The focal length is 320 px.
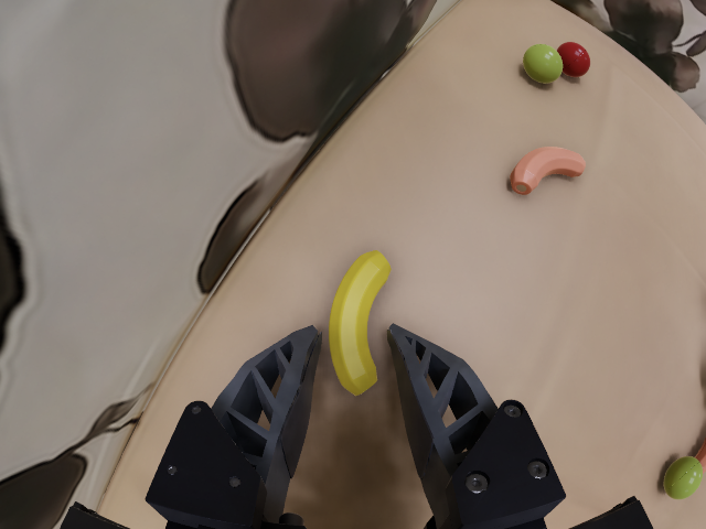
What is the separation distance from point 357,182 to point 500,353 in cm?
12.0

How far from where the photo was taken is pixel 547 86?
20.5 centimetres

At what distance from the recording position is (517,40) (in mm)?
222

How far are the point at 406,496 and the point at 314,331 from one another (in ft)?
0.323

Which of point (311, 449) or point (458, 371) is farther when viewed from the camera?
point (311, 449)

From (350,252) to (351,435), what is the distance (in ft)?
0.300

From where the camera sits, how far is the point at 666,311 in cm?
15.3

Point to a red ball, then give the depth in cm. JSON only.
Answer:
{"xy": [571, 52], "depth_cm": 18.3}

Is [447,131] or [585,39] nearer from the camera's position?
[447,131]

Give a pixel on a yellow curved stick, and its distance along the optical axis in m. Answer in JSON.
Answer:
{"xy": [342, 333], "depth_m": 0.134}

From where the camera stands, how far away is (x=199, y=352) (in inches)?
5.79

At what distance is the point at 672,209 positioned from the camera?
0.177m

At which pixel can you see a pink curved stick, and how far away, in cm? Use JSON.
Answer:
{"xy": [554, 155], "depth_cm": 16.3}

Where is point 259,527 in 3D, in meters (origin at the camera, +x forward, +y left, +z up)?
(0.048, 0.019, -0.054)

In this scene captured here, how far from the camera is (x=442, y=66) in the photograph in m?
0.204

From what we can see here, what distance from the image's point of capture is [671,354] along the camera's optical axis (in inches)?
5.69

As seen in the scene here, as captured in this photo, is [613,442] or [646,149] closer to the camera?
[613,442]

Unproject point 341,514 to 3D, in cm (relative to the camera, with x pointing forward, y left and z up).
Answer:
(12.5, 0.6, -12.5)

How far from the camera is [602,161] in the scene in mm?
185

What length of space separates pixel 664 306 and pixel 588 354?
0.312ft

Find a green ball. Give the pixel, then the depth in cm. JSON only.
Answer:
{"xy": [548, 63], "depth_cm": 17.6}
